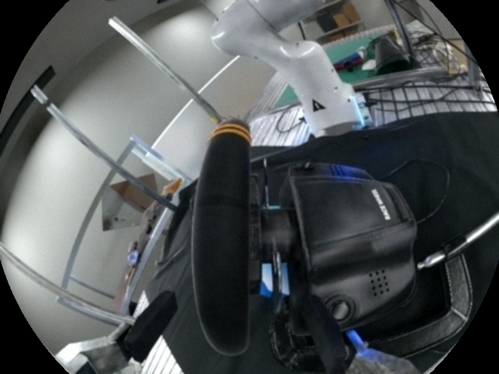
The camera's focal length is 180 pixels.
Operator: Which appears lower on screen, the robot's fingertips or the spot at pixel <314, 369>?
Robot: the spot at pixel <314, 369>
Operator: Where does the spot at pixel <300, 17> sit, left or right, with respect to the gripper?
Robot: right
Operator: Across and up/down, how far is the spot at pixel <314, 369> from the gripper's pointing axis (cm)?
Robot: 9.7 centimeters to the right, then 17.2 centimeters down
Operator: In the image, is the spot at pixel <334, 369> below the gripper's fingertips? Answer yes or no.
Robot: yes
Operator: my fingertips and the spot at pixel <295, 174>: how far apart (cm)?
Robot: 19.9 centimeters
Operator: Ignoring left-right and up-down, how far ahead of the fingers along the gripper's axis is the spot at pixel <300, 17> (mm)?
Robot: 90 millimeters
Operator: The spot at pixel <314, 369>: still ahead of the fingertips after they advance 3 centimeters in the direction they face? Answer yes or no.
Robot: yes
